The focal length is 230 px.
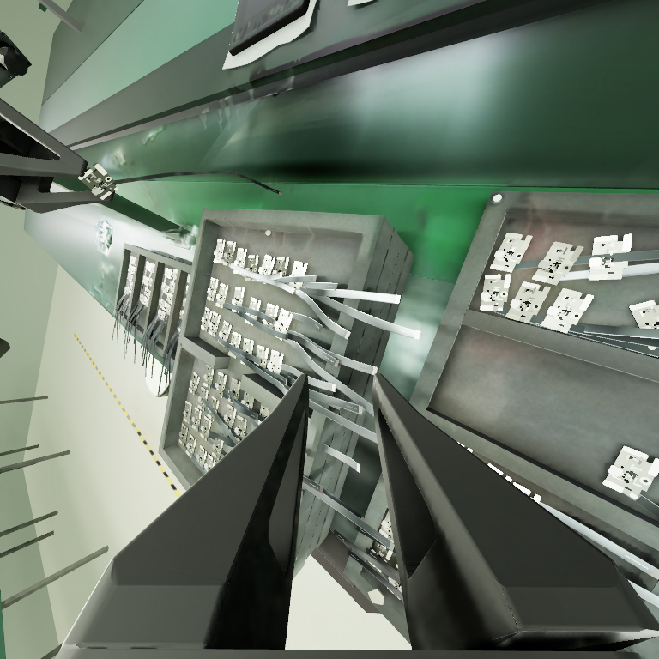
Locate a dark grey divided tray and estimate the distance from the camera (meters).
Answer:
(179, 282), 0.505 meters

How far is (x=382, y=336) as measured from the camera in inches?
11.39

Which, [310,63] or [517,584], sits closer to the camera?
[517,584]

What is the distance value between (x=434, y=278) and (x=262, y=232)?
0.23 m

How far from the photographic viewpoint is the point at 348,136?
1.186 feet

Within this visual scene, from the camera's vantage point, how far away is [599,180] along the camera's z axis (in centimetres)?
21.4

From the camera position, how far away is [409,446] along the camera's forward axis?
0.200 feet

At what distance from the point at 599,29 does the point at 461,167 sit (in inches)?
5.81

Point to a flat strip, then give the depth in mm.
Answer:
[344, 406], 210 mm

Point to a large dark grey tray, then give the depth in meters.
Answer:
(363, 244), 0.212 meters

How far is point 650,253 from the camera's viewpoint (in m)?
0.18

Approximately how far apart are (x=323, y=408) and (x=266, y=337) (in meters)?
0.13

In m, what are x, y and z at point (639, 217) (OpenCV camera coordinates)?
(0.238, -0.086, 0.179)

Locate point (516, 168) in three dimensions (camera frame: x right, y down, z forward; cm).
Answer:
(19.8, -17.0, 24.7)

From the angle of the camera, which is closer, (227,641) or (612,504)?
(227,641)

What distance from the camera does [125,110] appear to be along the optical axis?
3.076 feet

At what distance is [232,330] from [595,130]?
45.5 centimetres

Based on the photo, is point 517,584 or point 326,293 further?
point 326,293

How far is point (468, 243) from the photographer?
0.877 ft

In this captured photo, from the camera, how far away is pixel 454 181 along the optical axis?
27.8 cm
